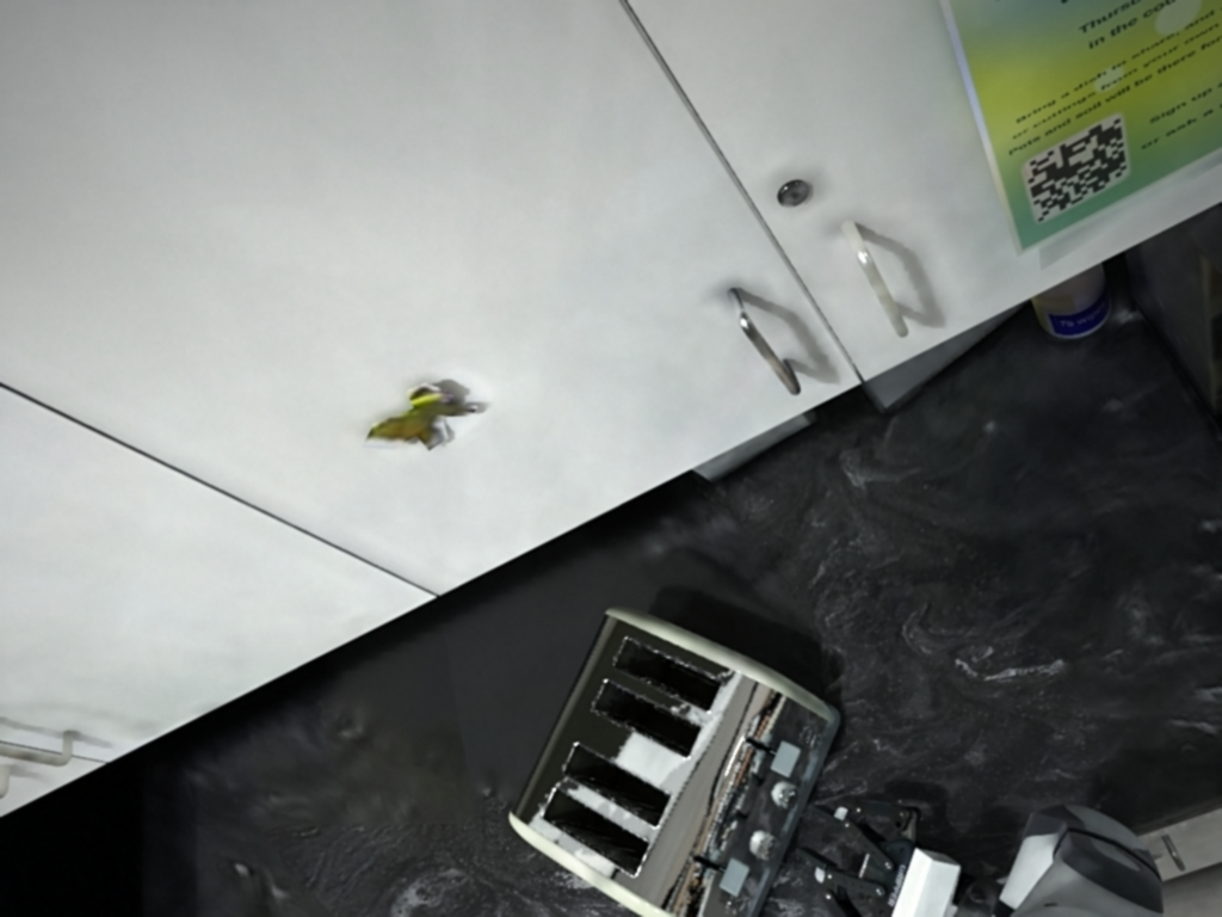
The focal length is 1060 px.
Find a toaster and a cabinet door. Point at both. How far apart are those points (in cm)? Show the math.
Toaster: at (633, 810), depth ≈ 106.9 cm
Cabinet door: at (92, 619), depth ≈ 81.8 cm
Offset across the image ≈ 48.0 cm
Depth offset = 106.9 − 81.8 = 25.1 cm
Distance = √(offset across the image² + depth offset²) = √(48.0² + 25.1²) = 54.2 cm
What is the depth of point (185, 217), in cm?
53.5
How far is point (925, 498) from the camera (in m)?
1.23
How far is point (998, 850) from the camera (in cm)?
104.8
